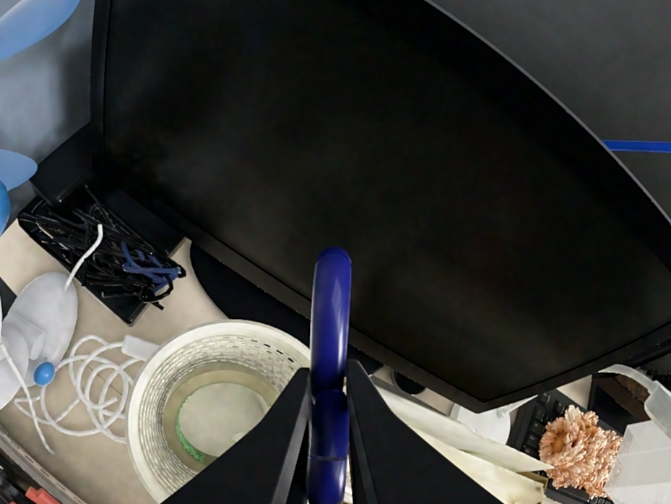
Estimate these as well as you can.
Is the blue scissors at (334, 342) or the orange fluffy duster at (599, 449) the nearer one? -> The blue scissors, it seems.
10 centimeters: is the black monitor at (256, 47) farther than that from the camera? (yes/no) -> Yes.
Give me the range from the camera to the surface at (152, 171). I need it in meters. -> The depth is 0.288 meters.
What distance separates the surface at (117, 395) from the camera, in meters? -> Its depth is about 0.314 meters.
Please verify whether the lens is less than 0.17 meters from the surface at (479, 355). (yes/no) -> No.
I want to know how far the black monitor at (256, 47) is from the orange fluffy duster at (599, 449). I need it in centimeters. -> The distance is about 57.4 centimeters.
